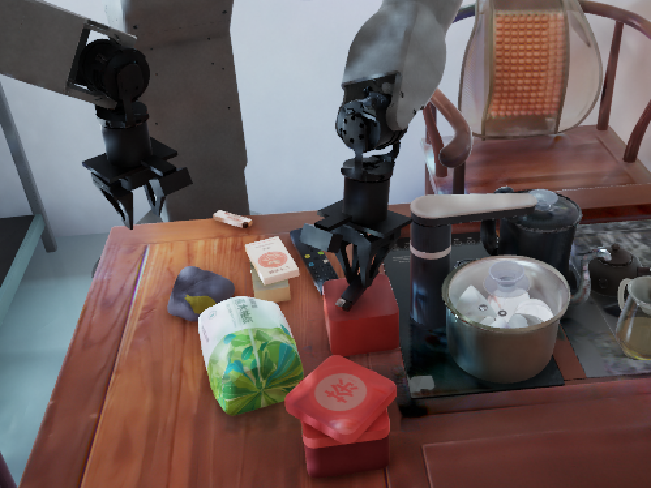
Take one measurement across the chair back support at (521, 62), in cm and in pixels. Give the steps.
Real span ≈ 38.7 cm
Edge pixels: (461, 64), (601, 61)
Apparent span = √((601 − 461)² + (64 − 61)²) = 140 px
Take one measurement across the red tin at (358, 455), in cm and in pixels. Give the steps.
Real span ≈ 9.1 cm
Edge pixels: (306, 461), (389, 452)
Apparent span = √((389 − 306)² + (461 − 452)²) = 83 px
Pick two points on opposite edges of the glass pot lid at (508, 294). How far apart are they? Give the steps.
Real span ≈ 15.5 cm
Edge pixels: (447, 294), (569, 294)
Apparent span = 569 − 447 = 122 px
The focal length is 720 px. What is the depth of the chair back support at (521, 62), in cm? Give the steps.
Distance from the camera = focal length × real span ÷ apparent span = 720 × 38.7 ÷ 140 = 199.0 cm
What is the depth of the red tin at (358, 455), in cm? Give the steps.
Distance from the camera = focal length × real span ÷ apparent span = 720 × 9.1 ÷ 83 = 78.9 cm
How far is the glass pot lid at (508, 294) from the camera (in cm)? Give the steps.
Distance from the camera = focal length × real span ÷ apparent span = 720 × 15.5 ÷ 122 = 91.5 cm
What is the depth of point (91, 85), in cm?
87.8
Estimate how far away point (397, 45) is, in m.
0.851
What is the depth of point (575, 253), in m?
1.216
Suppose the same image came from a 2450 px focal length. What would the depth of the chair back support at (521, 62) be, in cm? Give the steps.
Distance from the camera = focal length × real span ÷ apparent span = 2450 × 38.7 ÷ 140 = 677.2 cm
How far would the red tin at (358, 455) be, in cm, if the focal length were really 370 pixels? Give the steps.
Distance from the camera = focal length × real span ÷ apparent span = 370 × 9.1 ÷ 83 = 40.6 cm
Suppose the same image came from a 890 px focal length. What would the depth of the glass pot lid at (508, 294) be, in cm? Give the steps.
Distance from the camera = focal length × real span ÷ apparent span = 890 × 15.5 ÷ 122 = 113.1 cm
